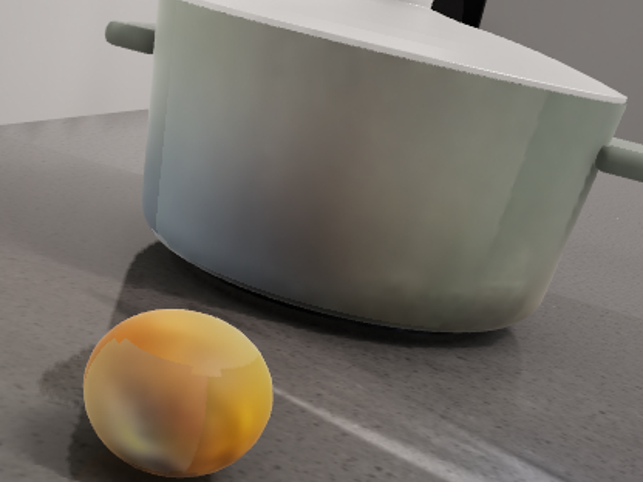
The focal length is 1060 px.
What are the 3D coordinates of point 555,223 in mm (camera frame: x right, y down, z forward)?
(116, -9, 531)

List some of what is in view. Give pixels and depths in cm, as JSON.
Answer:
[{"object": "round fruit", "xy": [210, 394], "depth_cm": 31.0}, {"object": "pot lid", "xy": [348, 22], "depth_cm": 48.4}]

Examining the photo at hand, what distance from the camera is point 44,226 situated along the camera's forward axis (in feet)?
1.88

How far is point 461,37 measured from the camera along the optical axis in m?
0.51

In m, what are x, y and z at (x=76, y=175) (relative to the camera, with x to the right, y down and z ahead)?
(-0.166, -0.045, 0.715)

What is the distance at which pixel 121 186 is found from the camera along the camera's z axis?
28.17 inches

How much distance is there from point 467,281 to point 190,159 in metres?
0.15

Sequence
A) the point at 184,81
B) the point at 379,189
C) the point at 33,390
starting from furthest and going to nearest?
1. the point at 184,81
2. the point at 379,189
3. the point at 33,390

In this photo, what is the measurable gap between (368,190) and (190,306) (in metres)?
0.10

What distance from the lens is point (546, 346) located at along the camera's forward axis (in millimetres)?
577

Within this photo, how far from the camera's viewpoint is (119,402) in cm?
30.9

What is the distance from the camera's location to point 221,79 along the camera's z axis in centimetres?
49.5

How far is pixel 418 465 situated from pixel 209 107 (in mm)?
207

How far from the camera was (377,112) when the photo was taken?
46.9cm

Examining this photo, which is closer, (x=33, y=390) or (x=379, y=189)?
(x=33, y=390)

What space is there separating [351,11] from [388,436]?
0.21 metres

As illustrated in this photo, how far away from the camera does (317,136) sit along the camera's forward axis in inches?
18.80

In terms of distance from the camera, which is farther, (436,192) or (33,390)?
(436,192)
